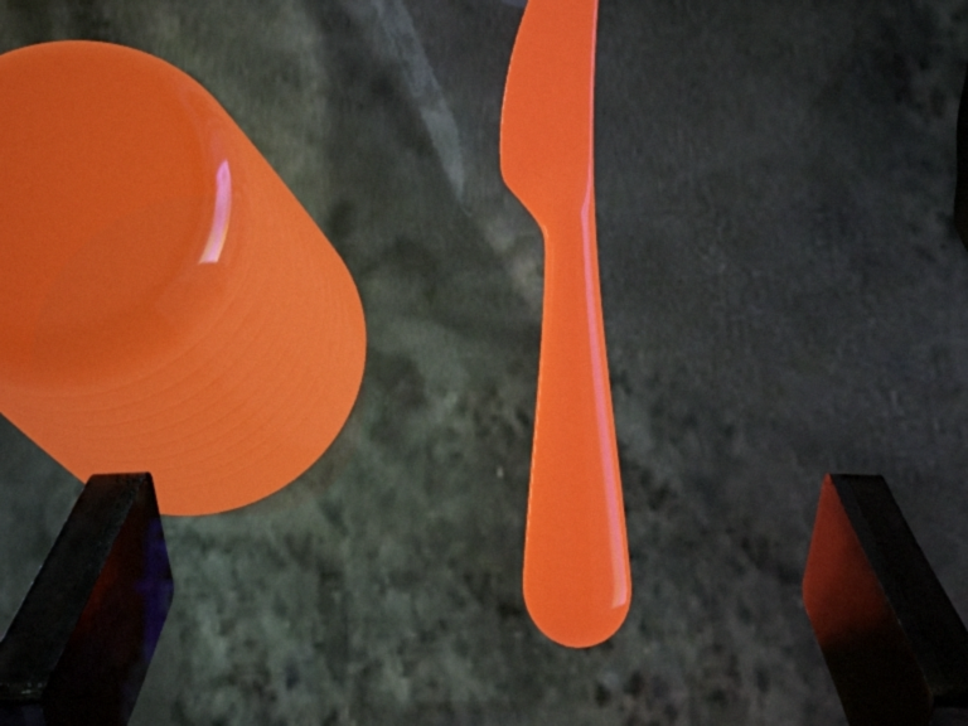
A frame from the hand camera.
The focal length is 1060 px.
Operator: Is the orange knife at (570, 398) on the gripper's right or left side?
Robot: Right
Operator: Given the gripper's current pointing direction, how far ahead of the fingertips is the surface at (964, 246), in centimeters? Round it. Write numbers in words.
Robot: Ten centimetres
Operator: Left/right offset of the surface at (964, 246) with respect to the end effector, in centimeters? Round it. Write numbers in words.
Robot: Right by eleven centimetres
Operator: How far laterally do the gripper fingers have to travel to be aligned with the surface at (954, 211), in centimeters? Round it. Write numbers in words.
Robot: Right by eleven centimetres
Operator: Distance from the jaw tips to the orange knife at (570, 398) along the approach axis, in centimeters? Round it. Write numbers in words.
Robot: Seven centimetres
